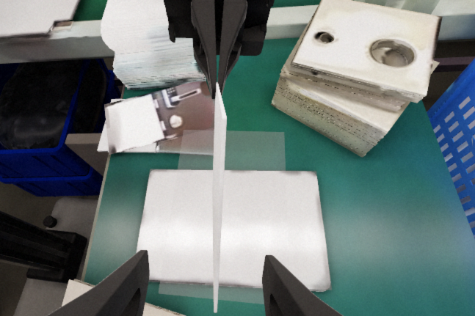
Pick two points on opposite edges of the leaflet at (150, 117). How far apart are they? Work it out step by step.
True span ≈ 19.5 cm
Opposite edges: (106, 129), (212, 102)
Apparent span = √((212 − 106)² + (129 − 102)²) = 109 px
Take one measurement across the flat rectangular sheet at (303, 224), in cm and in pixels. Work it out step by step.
True span ≈ 16.5 cm
Opposite edges: (297, 170), (311, 288)
Apparent span = √((311 − 297)² + (288 − 170)²) = 119 px
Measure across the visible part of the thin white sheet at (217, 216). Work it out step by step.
True span ≈ 11.8 cm
Opposite edges: (214, 313), (221, 96)
Apparent span = √((221 − 214)² + (313 − 96)²) = 217 px
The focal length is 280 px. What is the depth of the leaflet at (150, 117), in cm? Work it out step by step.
Depth = focal length × true span ÷ apparent span = 280 × 19.5 ÷ 109 = 50.1 cm
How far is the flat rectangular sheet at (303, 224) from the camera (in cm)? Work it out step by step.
Depth = focal length × true span ÷ apparent span = 280 × 16.5 ÷ 119 = 38.8 cm
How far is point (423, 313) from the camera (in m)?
0.33
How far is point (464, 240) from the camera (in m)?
0.36
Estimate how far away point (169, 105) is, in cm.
49.8
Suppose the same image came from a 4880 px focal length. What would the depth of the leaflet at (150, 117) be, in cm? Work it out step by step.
Depth = focal length × true span ÷ apparent span = 4880 × 19.5 ÷ 109 = 873.0 cm
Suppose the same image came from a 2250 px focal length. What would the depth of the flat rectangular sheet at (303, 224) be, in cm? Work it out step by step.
Depth = focal length × true span ÷ apparent span = 2250 × 16.5 ÷ 119 = 312.0 cm
